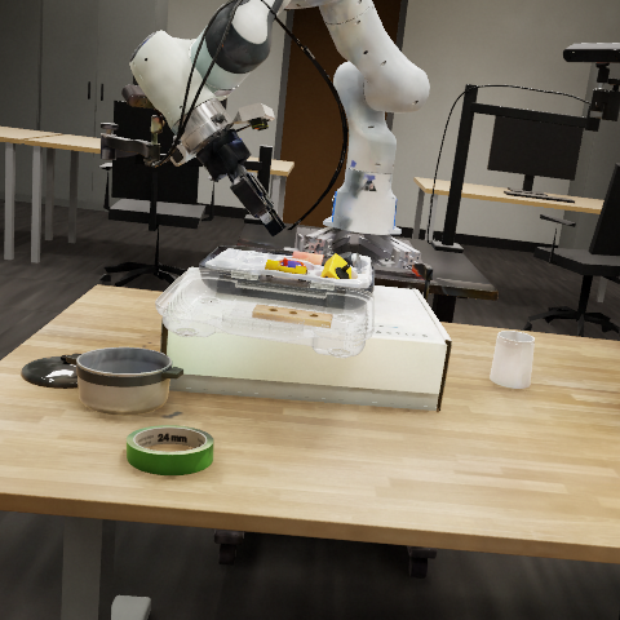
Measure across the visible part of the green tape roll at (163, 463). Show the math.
Actual size ≈ 9.9 cm
Edges: (126, 450), (214, 450)
Size in the image = 214 − 126 = 88 px
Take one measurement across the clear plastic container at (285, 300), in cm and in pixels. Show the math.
Actual size ≈ 30.1 cm
Edges: (170, 285), (374, 312)
Size in the image = √((374 − 170)² + (312 − 285)²) = 206 px
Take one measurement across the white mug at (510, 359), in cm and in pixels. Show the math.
Actual size ≈ 6.6 cm
Edges: (493, 356), (532, 363)
Size in the image = √((532 − 493)² + (363 − 356)²) = 40 px
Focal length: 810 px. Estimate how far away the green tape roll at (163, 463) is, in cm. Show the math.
Distance = focal length × actual size / size in the image = 810 × 9.9 / 88 = 91.1 cm
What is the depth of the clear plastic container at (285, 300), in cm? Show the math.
Distance = focal length × actual size / size in the image = 810 × 30.1 / 206 = 118.4 cm
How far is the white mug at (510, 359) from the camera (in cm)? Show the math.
Distance = focal length × actual size / size in the image = 810 × 6.6 / 40 = 133.7 cm
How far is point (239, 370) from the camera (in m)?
1.18
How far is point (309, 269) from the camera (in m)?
1.40
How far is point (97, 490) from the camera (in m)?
0.87
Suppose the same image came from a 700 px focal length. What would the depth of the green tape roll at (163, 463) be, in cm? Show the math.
Distance = focal length × actual size / size in the image = 700 × 9.9 / 88 = 78.8 cm
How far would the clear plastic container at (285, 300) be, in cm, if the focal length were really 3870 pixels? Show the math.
Distance = focal length × actual size / size in the image = 3870 × 30.1 / 206 = 565.5 cm
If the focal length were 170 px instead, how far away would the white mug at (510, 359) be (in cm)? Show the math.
Distance = focal length × actual size / size in the image = 170 × 6.6 / 40 = 28.1 cm
